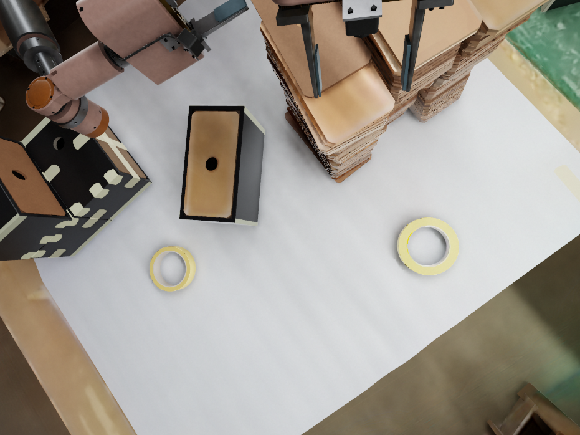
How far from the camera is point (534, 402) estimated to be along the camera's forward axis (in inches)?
44.15

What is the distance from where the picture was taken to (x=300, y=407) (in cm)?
68.1

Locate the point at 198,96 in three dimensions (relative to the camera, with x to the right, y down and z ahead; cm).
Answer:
(-20.8, -27.6, 77.7)

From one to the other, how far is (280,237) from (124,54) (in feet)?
1.373

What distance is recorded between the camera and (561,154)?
615mm

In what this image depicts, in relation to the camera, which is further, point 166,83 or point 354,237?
point 166,83

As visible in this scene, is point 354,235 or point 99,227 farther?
point 99,227

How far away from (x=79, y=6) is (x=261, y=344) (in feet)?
2.043

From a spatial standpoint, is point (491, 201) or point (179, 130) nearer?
point (491, 201)

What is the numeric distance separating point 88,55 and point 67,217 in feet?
1.220

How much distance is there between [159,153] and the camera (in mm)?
787

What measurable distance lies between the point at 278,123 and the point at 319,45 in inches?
12.63

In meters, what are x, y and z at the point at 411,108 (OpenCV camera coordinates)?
(0.243, -0.218, 0.667)

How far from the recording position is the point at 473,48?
15.67 inches

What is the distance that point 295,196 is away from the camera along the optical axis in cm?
71.4

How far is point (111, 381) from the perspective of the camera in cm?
77.3

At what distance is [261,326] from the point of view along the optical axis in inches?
27.95

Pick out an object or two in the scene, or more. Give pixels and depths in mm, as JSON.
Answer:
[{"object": "yellow tape roll", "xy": [152, 272], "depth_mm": 743}, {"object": "taped black box", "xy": [72, 156], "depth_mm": 704}, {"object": "panel", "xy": [208, 191], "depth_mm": 612}]
